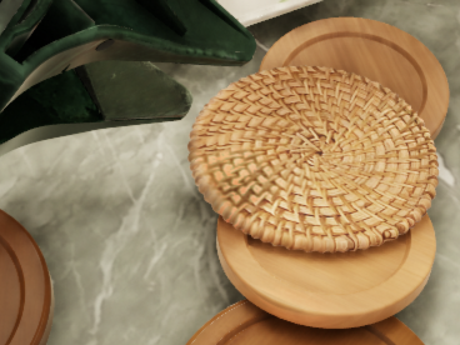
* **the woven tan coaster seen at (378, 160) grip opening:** 109 mm
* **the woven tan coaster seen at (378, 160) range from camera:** 412 mm
